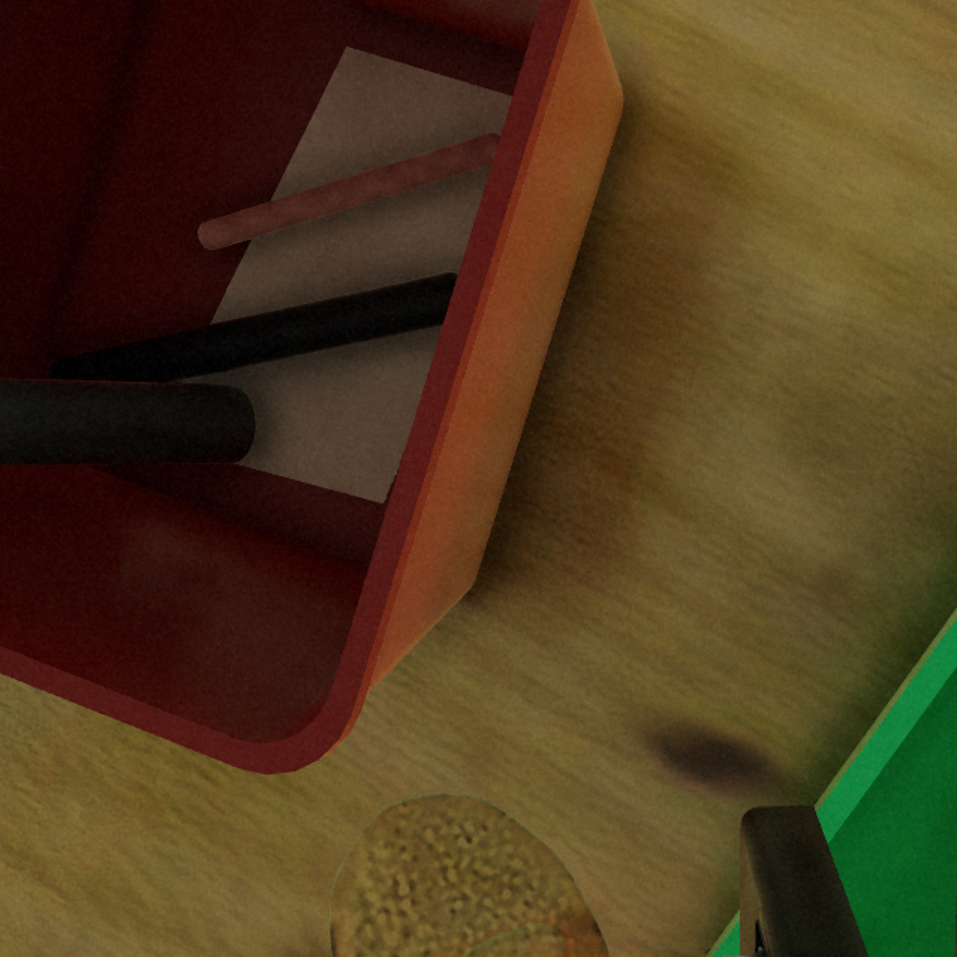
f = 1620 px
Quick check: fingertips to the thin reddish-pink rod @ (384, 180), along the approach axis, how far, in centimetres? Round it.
Close to 17 cm.
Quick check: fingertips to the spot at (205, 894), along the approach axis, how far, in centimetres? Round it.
Close to 17 cm.
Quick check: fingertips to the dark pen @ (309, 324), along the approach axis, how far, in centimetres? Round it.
Close to 16 cm.
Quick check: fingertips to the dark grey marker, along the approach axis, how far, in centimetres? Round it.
Close to 13 cm.
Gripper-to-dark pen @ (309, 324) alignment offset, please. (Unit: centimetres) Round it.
Slide 8 cm to the left and 4 cm up.
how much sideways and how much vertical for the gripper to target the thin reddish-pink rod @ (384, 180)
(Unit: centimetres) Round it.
Just 7 cm to the left and 7 cm up.
